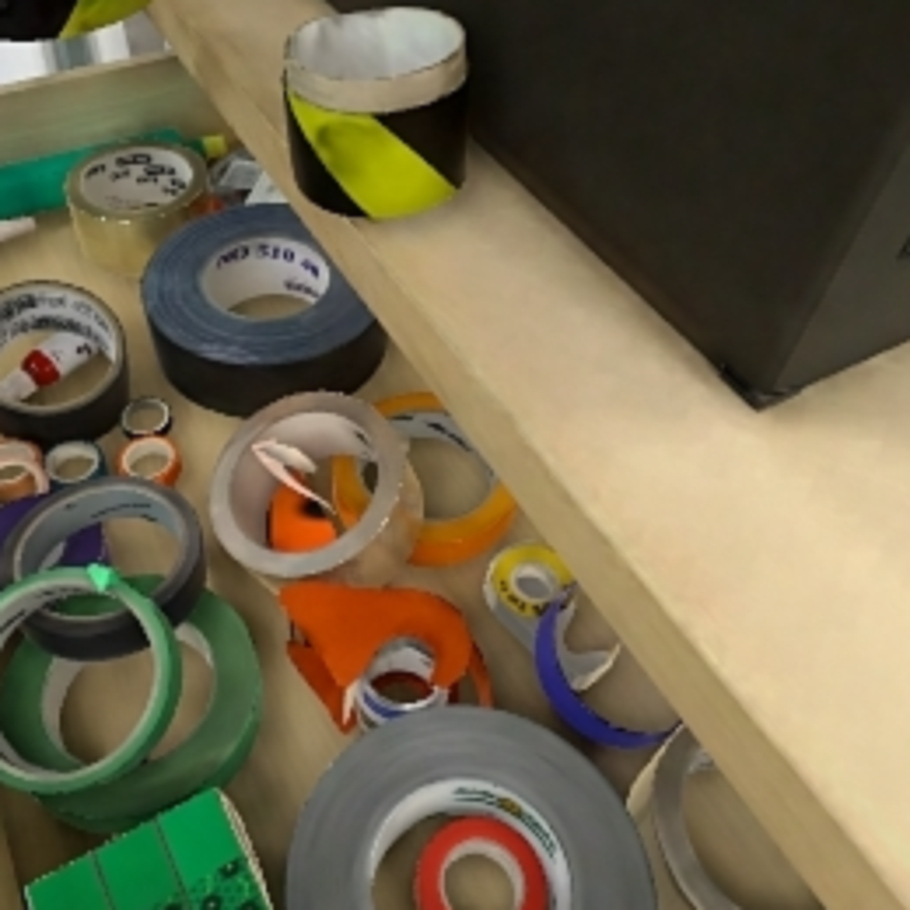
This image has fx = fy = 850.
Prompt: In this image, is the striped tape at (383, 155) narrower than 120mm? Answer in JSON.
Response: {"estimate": true}

